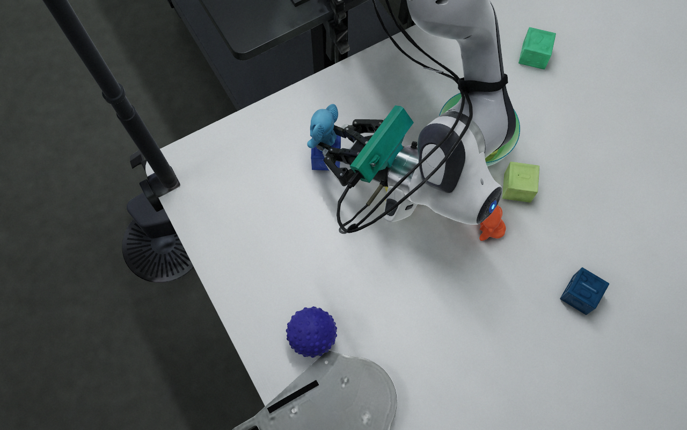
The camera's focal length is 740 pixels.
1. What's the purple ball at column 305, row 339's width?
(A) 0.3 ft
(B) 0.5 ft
(A) 0.3 ft
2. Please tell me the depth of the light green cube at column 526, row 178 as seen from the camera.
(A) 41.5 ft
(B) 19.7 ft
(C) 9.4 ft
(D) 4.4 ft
(D) 4.4 ft
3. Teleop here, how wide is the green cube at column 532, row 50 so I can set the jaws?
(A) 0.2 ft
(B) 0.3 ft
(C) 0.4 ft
(A) 0.2 ft
